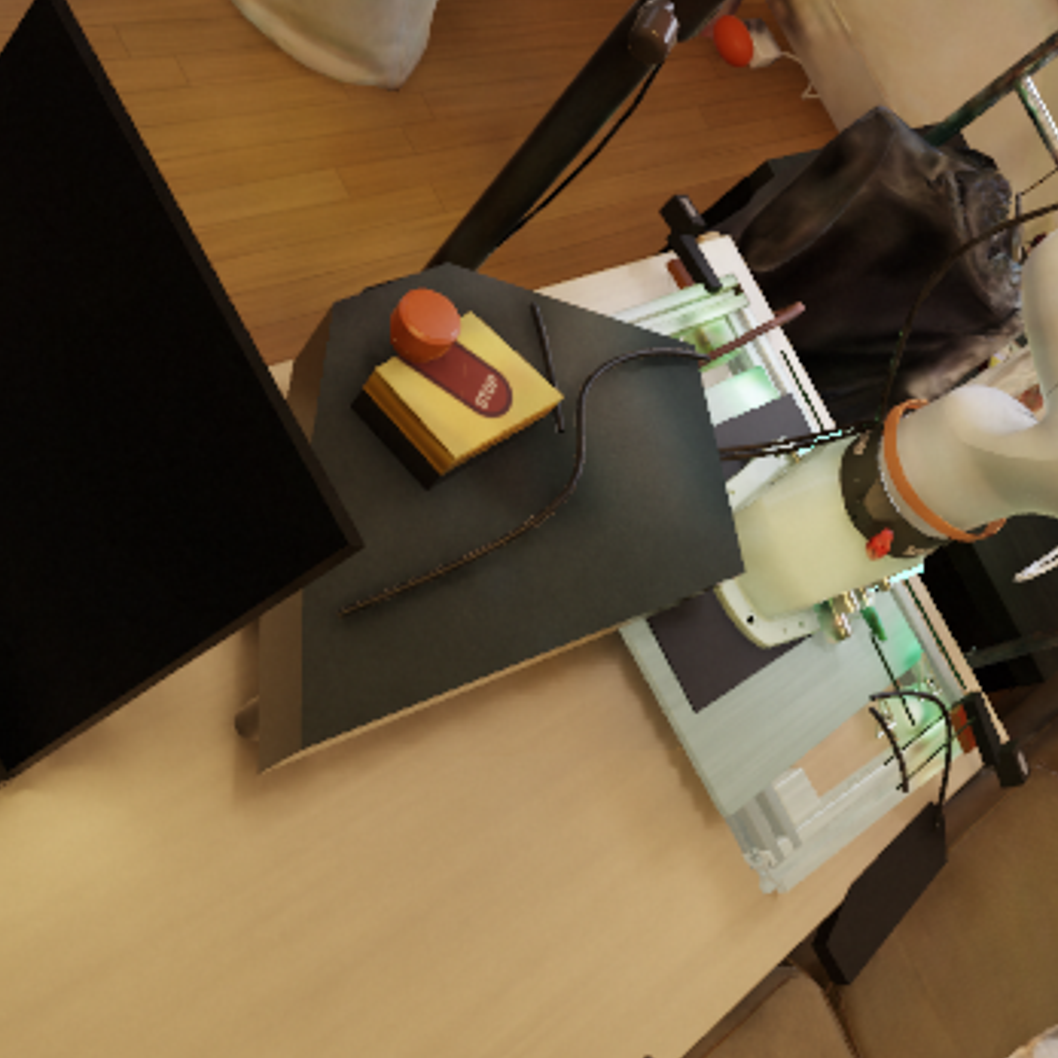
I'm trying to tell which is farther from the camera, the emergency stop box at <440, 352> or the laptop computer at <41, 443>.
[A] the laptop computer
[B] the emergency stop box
B

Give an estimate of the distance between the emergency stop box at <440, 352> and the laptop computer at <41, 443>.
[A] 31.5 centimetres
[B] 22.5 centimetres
B

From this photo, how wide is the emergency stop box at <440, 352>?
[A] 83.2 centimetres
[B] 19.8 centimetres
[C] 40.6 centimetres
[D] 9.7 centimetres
D

